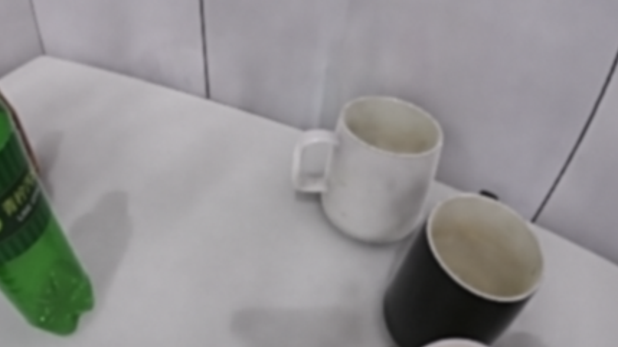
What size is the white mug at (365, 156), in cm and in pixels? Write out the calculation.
Actual size ≈ 12.0 cm
Edges: (344, 233), (383, 96)
Apparent size = √((383 - 344)² + (233 - 96)²) = 142 px
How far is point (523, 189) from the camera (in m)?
0.318
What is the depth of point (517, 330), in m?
0.254
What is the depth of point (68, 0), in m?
0.498
